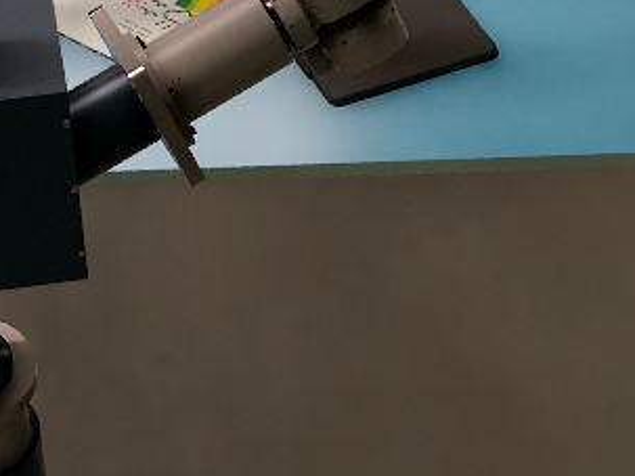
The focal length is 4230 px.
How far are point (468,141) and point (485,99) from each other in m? ~0.07m
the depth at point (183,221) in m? ~4.31m
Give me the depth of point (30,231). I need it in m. ~3.77m
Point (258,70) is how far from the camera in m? ~3.80m
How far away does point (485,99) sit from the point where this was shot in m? ~4.32m
